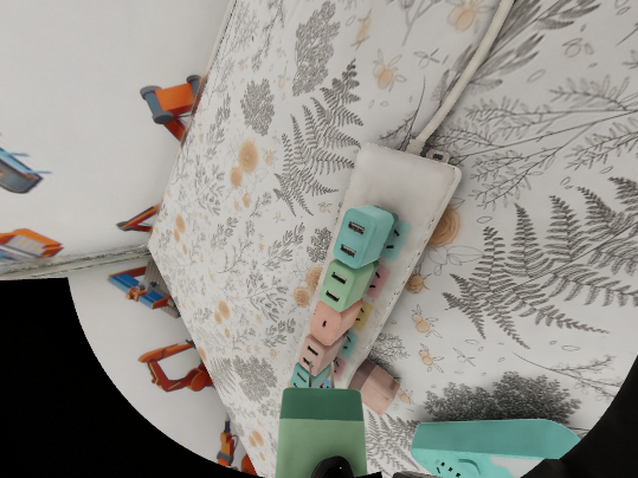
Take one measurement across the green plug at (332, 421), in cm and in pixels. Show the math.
Real size ≈ 4.0 cm
Edges: (279, 421), (364, 421)
Apparent size = 364 - 279 = 85 px
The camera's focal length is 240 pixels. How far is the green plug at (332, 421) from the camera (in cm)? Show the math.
Depth = focal length × real size / apparent size = 240 × 4.0 / 85 = 11.3 cm
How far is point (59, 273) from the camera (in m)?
0.558
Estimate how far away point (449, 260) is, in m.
0.203
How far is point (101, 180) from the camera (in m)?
0.430
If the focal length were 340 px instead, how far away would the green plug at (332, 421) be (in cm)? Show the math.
Depth = focal length × real size / apparent size = 340 × 4.0 / 85 = 16.0 cm
